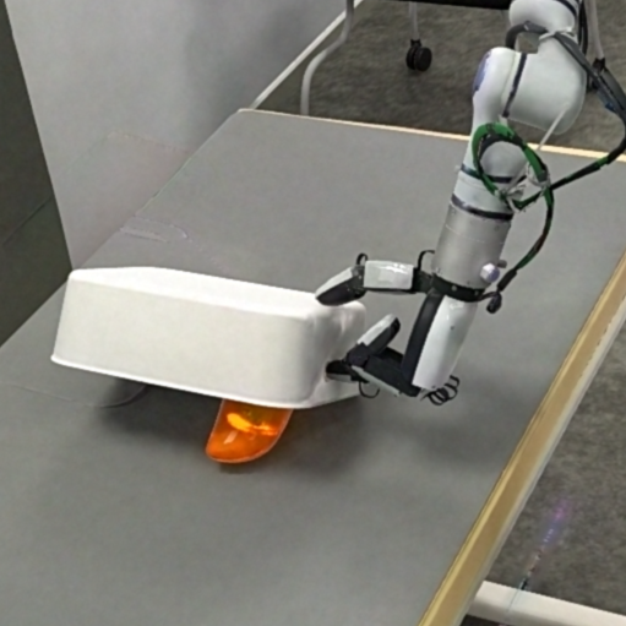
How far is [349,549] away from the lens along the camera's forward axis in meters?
1.369

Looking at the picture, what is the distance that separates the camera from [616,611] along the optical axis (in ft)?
7.570

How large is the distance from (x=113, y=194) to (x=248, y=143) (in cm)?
123.6

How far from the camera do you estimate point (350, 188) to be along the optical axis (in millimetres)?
1898

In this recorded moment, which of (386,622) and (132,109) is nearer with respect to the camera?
(386,622)

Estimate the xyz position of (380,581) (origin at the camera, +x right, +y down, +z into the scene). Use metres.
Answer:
(0.058, 0.233, 1.332)

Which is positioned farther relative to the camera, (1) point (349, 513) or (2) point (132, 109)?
(2) point (132, 109)

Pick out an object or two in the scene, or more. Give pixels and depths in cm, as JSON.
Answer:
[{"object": "white box", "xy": [270, 349], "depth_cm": 138.3}]

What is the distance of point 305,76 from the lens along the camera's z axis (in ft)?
10.800

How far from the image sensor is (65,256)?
112.95 inches

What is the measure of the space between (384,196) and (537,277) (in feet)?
0.859

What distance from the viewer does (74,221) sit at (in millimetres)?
3095

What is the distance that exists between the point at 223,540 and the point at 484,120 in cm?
44.4

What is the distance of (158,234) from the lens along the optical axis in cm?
185.4

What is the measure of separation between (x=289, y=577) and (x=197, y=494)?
0.493 ft

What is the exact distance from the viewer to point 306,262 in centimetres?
176.7

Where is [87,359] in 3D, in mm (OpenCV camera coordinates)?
(-212, 44, 1456)

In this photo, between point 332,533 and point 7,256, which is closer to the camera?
point 332,533
